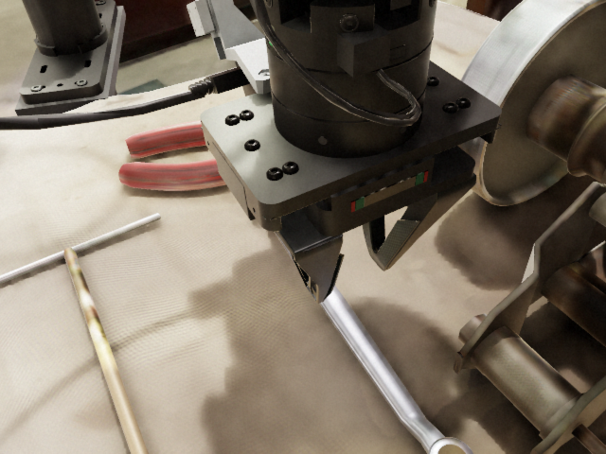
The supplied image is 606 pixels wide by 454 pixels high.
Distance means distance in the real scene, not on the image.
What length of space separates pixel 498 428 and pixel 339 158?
0.492ft

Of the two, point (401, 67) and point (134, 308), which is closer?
point (401, 67)

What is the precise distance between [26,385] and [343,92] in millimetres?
219

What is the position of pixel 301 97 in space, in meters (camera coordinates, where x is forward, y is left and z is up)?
(0.174, 0.001, 0.043)

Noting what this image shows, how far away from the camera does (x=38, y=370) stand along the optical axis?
271 mm

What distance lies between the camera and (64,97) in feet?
1.507

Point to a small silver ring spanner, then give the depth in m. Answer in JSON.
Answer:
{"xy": [396, 393], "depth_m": 0.248}

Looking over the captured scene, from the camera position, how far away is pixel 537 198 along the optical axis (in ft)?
1.151

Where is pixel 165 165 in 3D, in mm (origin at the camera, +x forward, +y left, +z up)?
(366, 96, 43)

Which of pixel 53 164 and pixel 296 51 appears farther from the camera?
pixel 53 164

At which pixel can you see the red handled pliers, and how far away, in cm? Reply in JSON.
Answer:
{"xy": [199, 180], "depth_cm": 35.9}

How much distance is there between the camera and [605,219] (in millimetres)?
233

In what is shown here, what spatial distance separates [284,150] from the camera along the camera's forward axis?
0.190 metres

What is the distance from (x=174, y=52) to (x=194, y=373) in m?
1.115

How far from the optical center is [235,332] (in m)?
0.283

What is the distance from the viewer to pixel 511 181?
0.338m

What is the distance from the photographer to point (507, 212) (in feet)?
1.123

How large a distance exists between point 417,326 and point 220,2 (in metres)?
0.189

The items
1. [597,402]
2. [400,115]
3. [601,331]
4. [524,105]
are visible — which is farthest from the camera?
[524,105]
